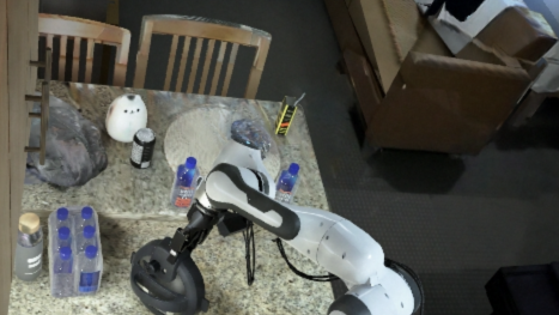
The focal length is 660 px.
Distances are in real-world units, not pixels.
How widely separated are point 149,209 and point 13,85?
103.6 cm

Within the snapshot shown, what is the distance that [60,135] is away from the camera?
6.125ft

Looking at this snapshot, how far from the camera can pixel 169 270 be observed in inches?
63.73

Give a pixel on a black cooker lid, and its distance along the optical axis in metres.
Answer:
[178,290], 1.641 metres

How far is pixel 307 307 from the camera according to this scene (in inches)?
76.38

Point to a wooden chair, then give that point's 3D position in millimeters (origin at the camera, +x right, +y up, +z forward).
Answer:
(210,29), at (-253, 466, 2397)

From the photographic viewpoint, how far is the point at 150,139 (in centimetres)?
188.8

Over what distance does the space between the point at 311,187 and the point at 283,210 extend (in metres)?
0.771

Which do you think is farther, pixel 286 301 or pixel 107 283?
pixel 286 301

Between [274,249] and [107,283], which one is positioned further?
[274,249]

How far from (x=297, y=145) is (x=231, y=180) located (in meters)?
0.835

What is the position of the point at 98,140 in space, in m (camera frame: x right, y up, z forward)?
(-0.533, 0.049, 1.937)

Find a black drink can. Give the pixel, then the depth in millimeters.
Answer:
(139,147), 1886 millimeters

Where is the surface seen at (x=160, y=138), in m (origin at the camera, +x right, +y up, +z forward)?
(-0.372, 0.060, 2.063)

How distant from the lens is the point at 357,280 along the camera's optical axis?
1286 millimetres

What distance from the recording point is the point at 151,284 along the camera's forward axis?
166.6 centimetres

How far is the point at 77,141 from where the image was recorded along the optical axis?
6.076ft

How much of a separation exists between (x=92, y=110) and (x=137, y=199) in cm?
37.0

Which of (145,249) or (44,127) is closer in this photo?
(44,127)

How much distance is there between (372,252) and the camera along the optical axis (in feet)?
4.193
